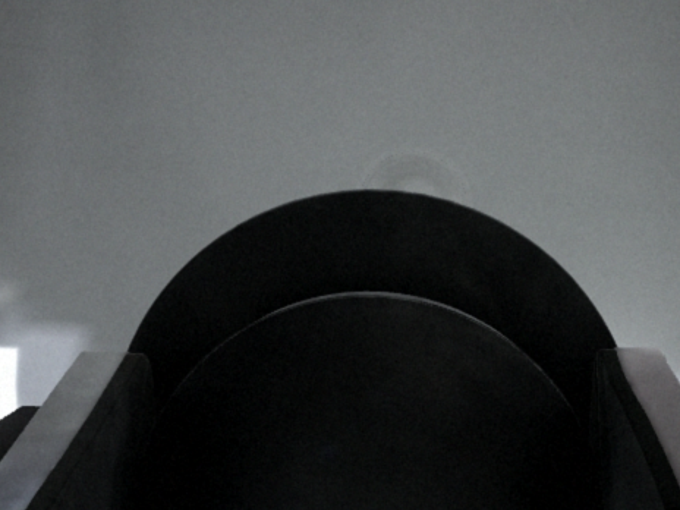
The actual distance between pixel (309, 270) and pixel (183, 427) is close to 2.4 centimetres.
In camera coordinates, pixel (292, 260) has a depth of 12.5 centimetres.
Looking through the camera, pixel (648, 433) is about 9.9 centimetres away.
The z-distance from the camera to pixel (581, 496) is 10.8 centimetres.
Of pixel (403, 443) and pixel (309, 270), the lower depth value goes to pixel (403, 443).
